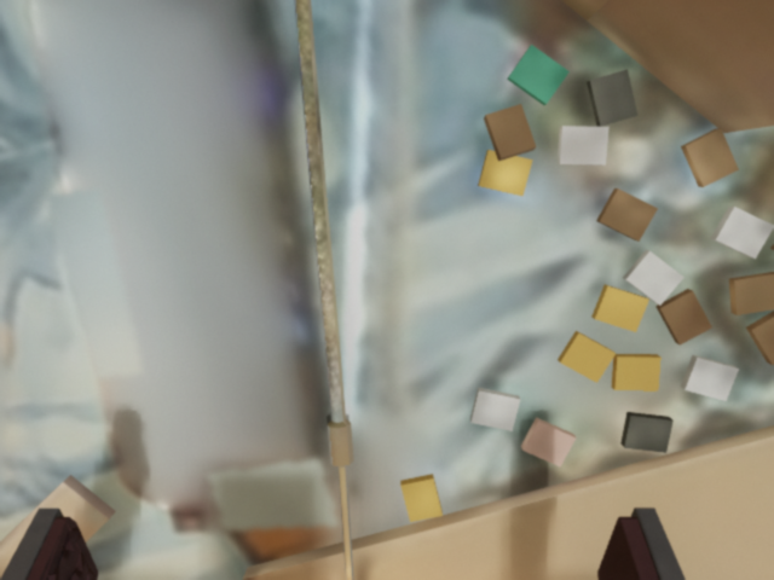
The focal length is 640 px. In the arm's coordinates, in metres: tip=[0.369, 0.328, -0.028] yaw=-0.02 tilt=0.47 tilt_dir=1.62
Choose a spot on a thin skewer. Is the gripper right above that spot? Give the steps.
Thin skewer: pixel (333, 353)
Going straight down, the gripper lands at: (366, 432)
Gap right in the picture ≈ -0.007 m
Gap up in the picture ≈ 0.023 m
Picture right, in the arm's axes = (cos(yaw), sin(yaw)) = (cos(-0.02), sin(-0.02)) = (1.000, -0.020)
Picture up, in the arm's axes = (-sin(yaw), cos(yaw)) = (0.020, 1.000)
Move = gap right * picture right + gap up * picture up = -0.007 * (1.000, -0.020) + 0.023 * (0.020, 1.000) = (-0.007, 0.023) m
Target = tip + move = (0.369, 0.328) + (-0.007, 0.023) = (0.362, 0.351) m
Length of the move = sqrt((-0.007)^2 + 0.023^2) = 0.024 m
Lined up (within 0.02 m)? 0.024 >= 0.02, so no
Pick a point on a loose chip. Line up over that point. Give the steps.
Loose chip: pixel (637, 373)
Going straight down, the gripper lands at: (366, 432)
Gap right in the picture ≈ 0.068 m
Gap up in the picture ≈ 0.017 m
Picture right, in the arm's axes = (cos(yaw), sin(yaw)) = (cos(-0.02), sin(-0.02)) = (1.000, -0.020)
Picture up, in the arm's axes = (-sin(yaw), cos(yaw)) = (0.020, 1.000)
Move = gap right * picture right + gap up * picture up = 0.068 * (1.000, -0.020) + 0.017 * (0.020, 1.000) = (0.068, 0.016) m
Target = tip + move = (0.369, 0.328) + (0.068, 0.016) = (0.437, 0.344) m
Length of the move = sqrt(0.068^2 + 0.016^2) = 0.070 m
Already lined up (within 0.02 m)? 0.070 >= 0.02, so no
